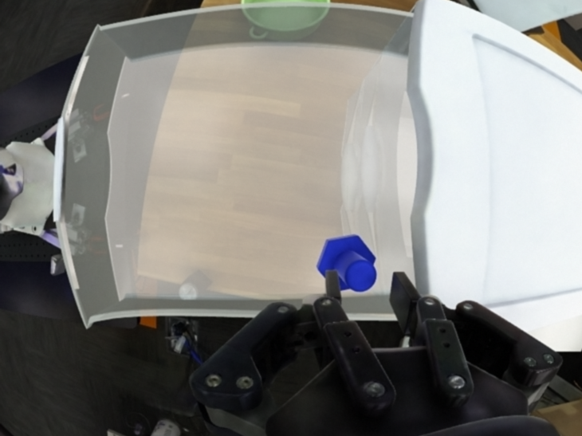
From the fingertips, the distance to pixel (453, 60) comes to 0.167 metres.
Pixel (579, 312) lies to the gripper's right.
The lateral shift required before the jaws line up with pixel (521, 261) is 0.133 metres to the right.
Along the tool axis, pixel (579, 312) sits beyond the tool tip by 0.012 metres.
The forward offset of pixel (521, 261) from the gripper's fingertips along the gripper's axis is 0.013 metres.
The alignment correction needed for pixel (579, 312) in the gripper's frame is 0.250 metres to the right and 0.048 metres down.
